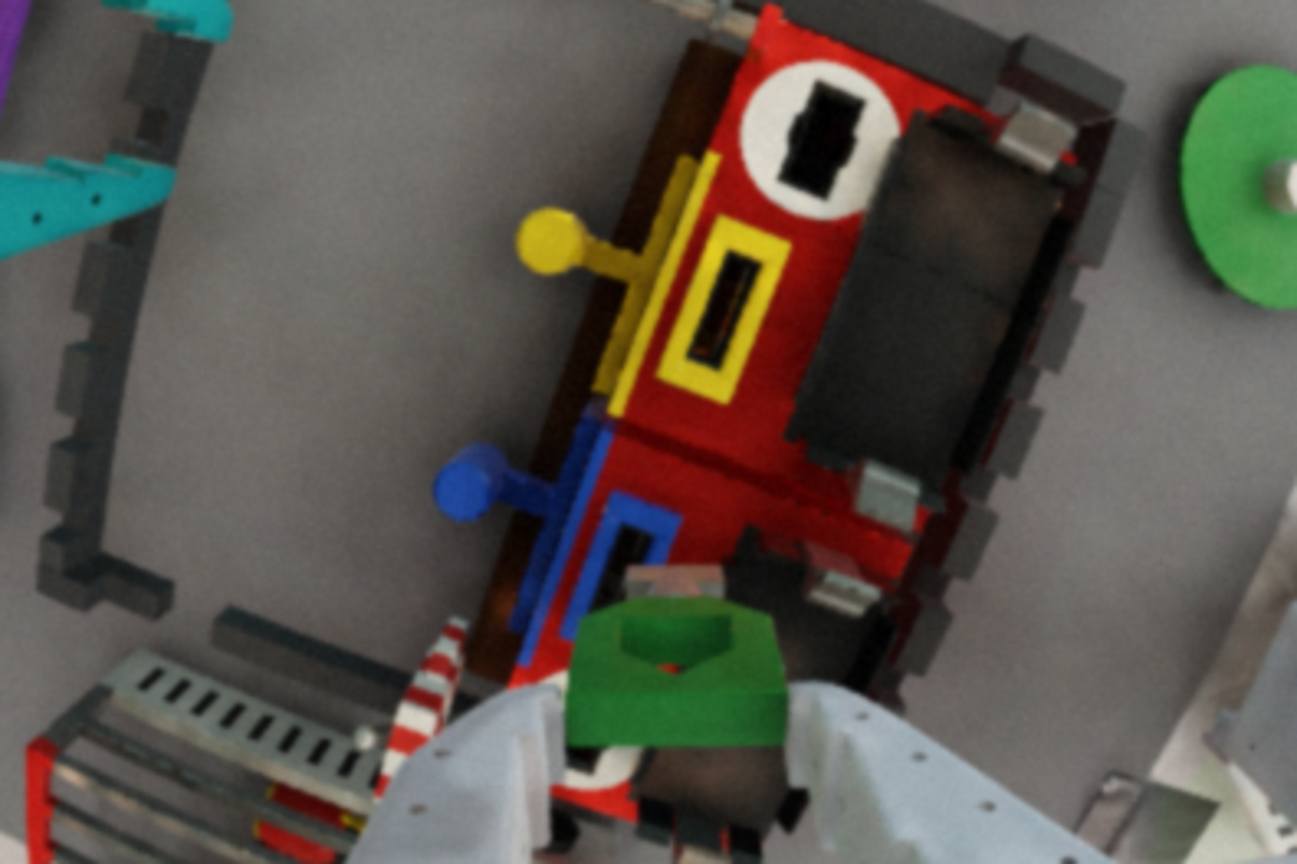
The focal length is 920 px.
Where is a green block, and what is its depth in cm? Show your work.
Pixel: (740, 645)
Endpoints: (572, 655), (781, 655)
Apparent size = 781 - 572 = 209 px
Real size ≈ 2.4 cm
Depth = focal length × real size / apparent size = 920 × 2.4 / 209 = 10.6 cm
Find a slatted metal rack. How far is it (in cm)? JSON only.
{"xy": [182, 698], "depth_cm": 20.5}
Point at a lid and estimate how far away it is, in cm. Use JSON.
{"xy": [1269, 185], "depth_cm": 16.6}
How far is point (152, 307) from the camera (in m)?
0.19
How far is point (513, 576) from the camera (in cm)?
20.4
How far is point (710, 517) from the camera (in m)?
0.16
